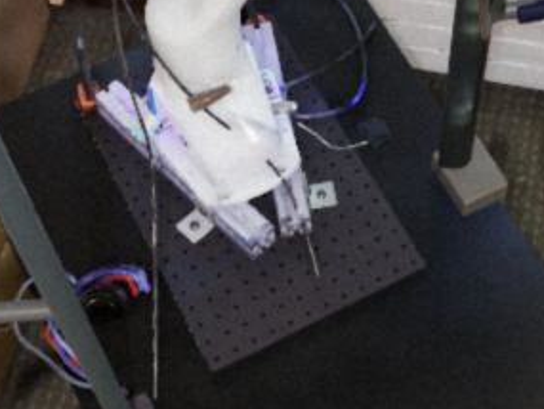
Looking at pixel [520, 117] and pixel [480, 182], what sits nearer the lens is pixel [480, 182].
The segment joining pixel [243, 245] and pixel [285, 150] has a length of 13 cm.
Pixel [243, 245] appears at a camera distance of 162 cm.
